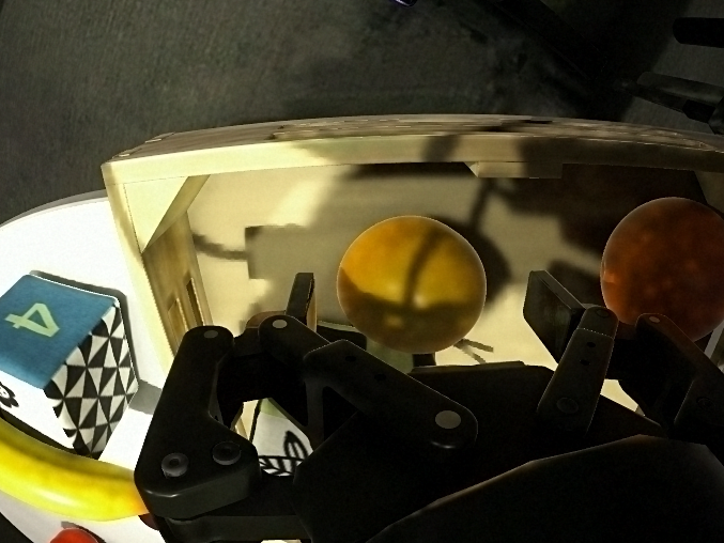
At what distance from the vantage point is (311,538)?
6.2cm

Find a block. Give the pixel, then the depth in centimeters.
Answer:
[58, 353], 16.5 centimeters

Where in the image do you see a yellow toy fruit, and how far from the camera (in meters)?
[390, 280], 0.151 meters

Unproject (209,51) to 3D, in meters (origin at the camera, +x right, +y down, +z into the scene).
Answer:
(-0.332, -0.479, 0.794)

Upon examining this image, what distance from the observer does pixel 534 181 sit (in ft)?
0.597

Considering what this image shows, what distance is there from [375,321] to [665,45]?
3.593 ft

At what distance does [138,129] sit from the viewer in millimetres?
875

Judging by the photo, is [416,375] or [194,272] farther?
[194,272]

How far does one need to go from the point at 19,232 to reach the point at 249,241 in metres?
0.160

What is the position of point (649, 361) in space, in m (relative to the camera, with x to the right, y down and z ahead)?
(0.093, 0.030, 0.113)

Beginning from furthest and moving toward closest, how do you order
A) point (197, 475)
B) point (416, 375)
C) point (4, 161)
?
1. point (4, 161)
2. point (416, 375)
3. point (197, 475)

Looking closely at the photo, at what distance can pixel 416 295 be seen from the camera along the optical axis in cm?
14.9

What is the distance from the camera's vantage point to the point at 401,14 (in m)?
0.758

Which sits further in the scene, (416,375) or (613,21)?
(613,21)

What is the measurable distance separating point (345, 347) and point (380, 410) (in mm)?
21

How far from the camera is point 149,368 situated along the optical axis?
0.249 m

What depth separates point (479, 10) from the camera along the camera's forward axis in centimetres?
74.6

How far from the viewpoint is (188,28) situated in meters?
0.766

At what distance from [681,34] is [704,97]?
87mm
